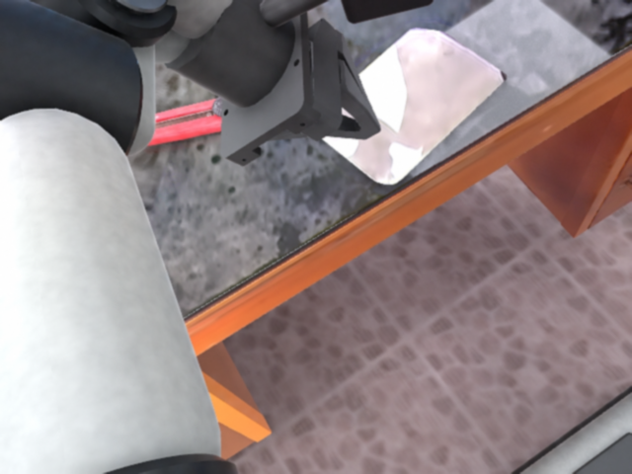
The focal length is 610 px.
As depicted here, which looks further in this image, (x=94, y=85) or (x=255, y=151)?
(x=255, y=151)

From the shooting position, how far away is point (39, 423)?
13.7 cm

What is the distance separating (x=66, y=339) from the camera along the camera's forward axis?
0.485 feet

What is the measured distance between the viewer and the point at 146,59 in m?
0.26

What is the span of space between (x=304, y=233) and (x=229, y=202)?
0.07 meters

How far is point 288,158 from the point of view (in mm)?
525

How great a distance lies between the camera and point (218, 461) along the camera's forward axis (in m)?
0.15

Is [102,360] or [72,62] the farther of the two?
[72,62]

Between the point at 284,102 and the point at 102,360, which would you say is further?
the point at 284,102

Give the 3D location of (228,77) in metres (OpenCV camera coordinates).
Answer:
(-0.044, -0.081, 0.311)

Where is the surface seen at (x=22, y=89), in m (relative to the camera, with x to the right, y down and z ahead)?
(-0.093, -0.047, 0.195)

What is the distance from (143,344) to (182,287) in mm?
339

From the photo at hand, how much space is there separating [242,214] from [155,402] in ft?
1.20

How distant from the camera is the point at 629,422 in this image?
903mm

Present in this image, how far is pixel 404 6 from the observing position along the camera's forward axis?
283 millimetres

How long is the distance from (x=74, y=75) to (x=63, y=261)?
78 mm

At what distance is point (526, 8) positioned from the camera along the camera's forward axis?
21.87 inches

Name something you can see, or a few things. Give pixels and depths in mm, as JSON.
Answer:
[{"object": "flat rectangular card", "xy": [410, 108], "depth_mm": 526}]
